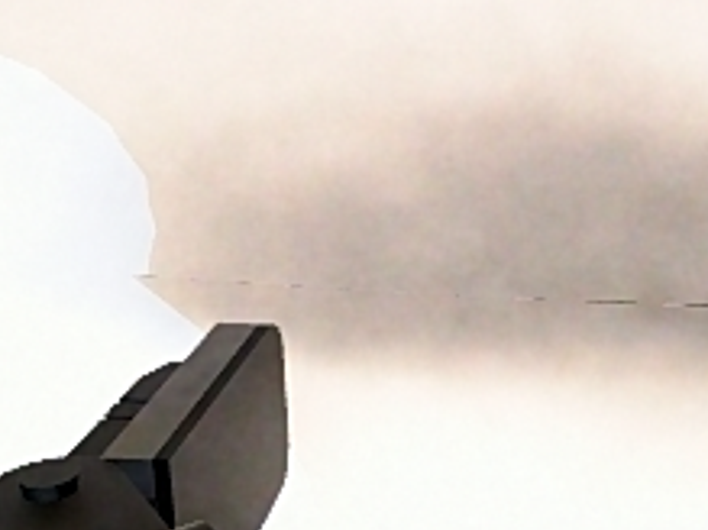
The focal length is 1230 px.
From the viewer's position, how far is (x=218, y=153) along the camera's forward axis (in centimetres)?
17.5

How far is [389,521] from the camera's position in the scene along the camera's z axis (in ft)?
0.63

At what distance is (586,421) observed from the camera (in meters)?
0.17

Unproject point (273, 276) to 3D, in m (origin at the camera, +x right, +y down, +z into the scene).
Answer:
(-0.011, 0.001, 0.179)

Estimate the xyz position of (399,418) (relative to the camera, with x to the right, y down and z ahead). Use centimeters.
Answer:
(0.7, 2.3, 18.4)

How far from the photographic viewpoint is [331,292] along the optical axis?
0.18 m

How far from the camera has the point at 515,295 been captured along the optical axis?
0.558 ft

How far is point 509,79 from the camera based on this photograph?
0.524 feet

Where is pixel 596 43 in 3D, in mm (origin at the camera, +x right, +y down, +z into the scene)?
(31, -29, 155)

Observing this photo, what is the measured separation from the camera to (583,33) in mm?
155

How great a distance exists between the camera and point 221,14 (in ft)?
0.54

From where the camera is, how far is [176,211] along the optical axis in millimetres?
180
